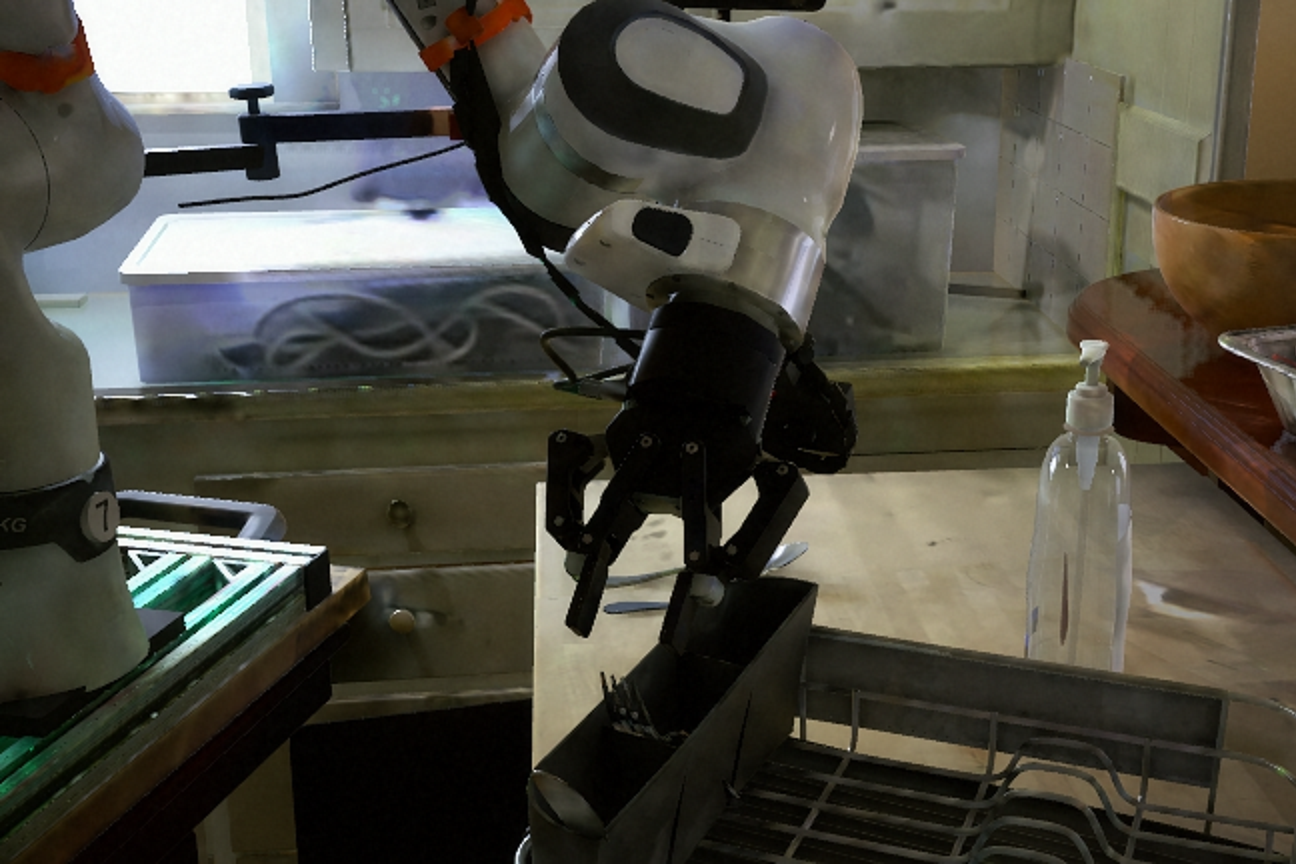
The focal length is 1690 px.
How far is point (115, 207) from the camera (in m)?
1.125
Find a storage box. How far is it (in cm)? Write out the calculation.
Pixel: (463, 333)
Endpoints: (363, 280), (365, 375)
Size in the image = √((365 - 363)² + (375 - 280)²) = 95 px
Actual size ≈ 11.6 cm
Distance from the camera = focal length · actual size / size in the image = 1690 · 11.6 / 95 = 206.4 cm
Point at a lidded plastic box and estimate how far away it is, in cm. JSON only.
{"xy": [303, 259], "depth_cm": 203.2}
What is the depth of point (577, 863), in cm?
75.2
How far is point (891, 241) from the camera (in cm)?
209.3
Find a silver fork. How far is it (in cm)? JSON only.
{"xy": [625, 719], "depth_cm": 83.4}
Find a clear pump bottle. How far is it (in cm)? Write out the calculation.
Pixel: (1083, 571)
Endpoints: (1032, 542), (1131, 550)
Size in the image = √((1131 - 1032)² + (550 - 542)²) = 99 px
Actual size ≈ 6.6 cm
Distance from the camera = focal length · actual size / size in the image = 1690 · 6.6 / 99 = 112.7 cm
